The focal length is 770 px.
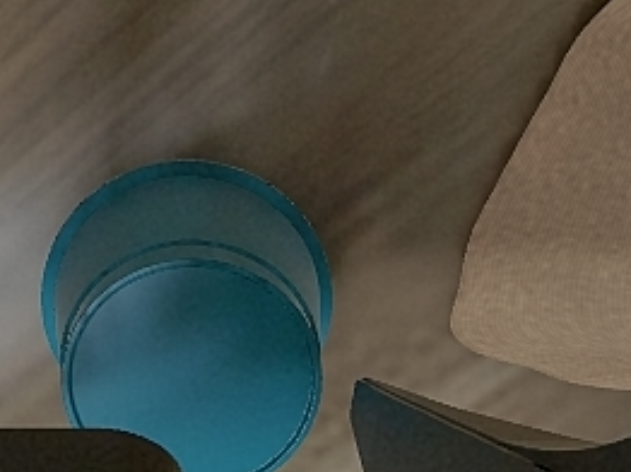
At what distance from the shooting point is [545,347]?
0.221 meters

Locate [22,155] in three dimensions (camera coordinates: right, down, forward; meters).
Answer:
(-0.073, -0.020, 0.183)

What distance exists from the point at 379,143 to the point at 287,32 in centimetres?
3.7

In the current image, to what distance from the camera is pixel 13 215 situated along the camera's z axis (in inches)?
7.40

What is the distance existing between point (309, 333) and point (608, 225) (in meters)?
0.085

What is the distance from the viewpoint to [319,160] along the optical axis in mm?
198

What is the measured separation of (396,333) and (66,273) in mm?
89

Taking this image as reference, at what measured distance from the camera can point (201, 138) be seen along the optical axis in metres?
0.191

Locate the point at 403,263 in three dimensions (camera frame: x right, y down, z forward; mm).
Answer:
(21, 6, 212)

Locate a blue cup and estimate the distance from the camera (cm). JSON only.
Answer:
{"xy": [189, 290], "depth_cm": 15.9}

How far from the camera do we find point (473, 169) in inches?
8.14

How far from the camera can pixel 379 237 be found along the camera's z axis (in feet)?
0.683

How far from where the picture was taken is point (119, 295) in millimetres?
156

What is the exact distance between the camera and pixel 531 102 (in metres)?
0.204
